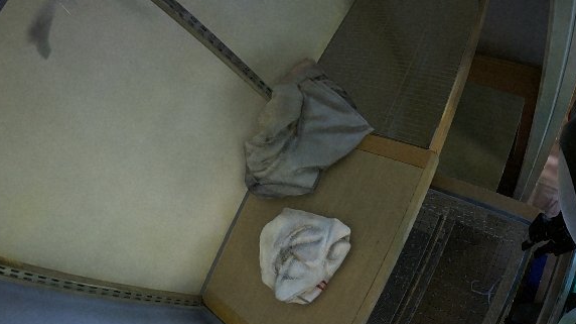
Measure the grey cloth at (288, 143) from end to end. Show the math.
Real size ≈ 36.5 cm
Opposite edges: (246, 186), (343, 89)
Apparent size = √((343 − 246)² + (186 − 89)²) = 137 px
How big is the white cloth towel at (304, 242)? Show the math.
Real size ≈ 19.4 cm
Opposite edges: (272, 290), (322, 216)
Apparent size = √((322 − 272)² + (290 − 216)²) = 89 px
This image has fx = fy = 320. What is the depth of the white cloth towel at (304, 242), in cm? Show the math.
Depth = focal length × real size / apparent size = 320 × 19.4 / 89 = 69.8 cm
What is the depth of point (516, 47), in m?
1.46
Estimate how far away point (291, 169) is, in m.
0.75
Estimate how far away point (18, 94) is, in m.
0.35
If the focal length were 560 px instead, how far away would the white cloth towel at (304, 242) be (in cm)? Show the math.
Depth = focal length × real size / apparent size = 560 × 19.4 / 89 = 122.1 cm
